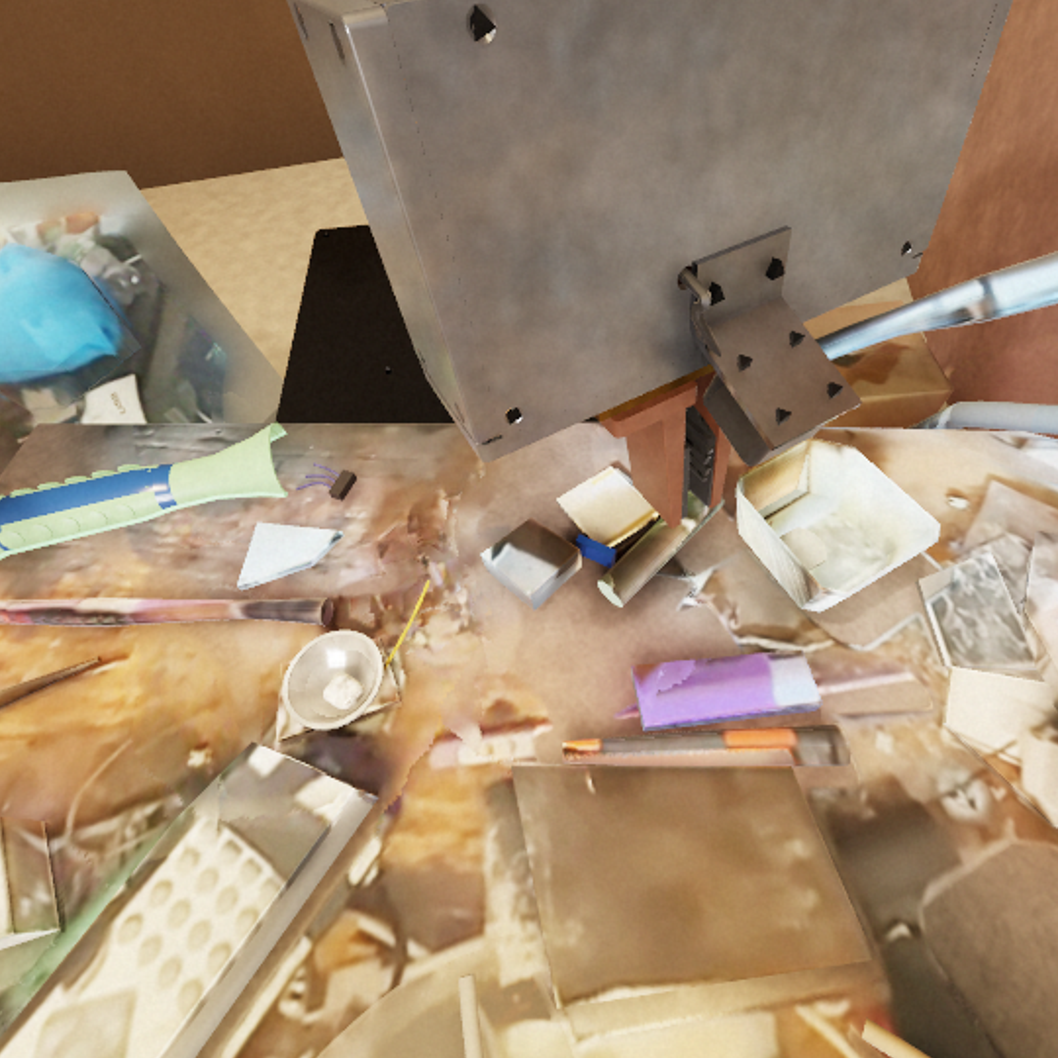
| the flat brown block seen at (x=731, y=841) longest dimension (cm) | 9.5 |
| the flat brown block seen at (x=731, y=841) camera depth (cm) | 19.2 |
